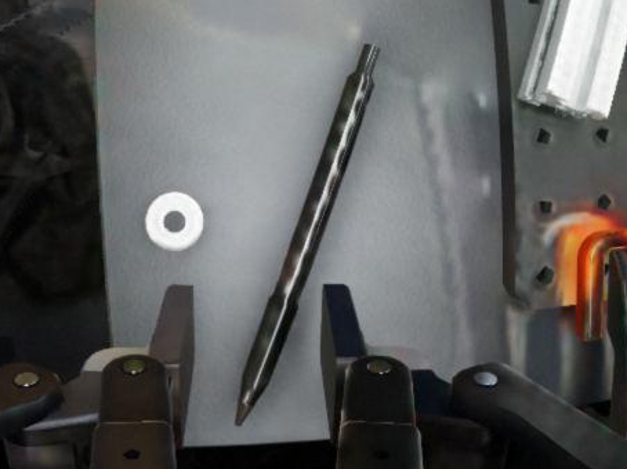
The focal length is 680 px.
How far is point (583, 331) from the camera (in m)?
0.221
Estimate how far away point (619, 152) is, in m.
0.230
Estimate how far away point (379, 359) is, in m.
0.117
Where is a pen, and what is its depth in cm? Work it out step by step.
Position in the image: (292, 288)
Edges: (240, 426), (373, 45)
Span in pixels = √((373 - 240)² + (426 - 45)²) = 404 px
Actual span ≈ 14.3 cm
Depth = focal length · actual span / span in pixels = 680 · 14.3 / 404 = 24.1 cm
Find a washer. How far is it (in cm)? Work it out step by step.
Position in the image: (170, 240)
Edges: (154, 201), (195, 242)
Span in pixels = √((195 - 154)² + (242 - 201)²) = 58 px
Actual span ≈ 2.0 cm
Depth = focal length · actual span / span in pixels = 680 · 2.0 / 58 = 23.4 cm
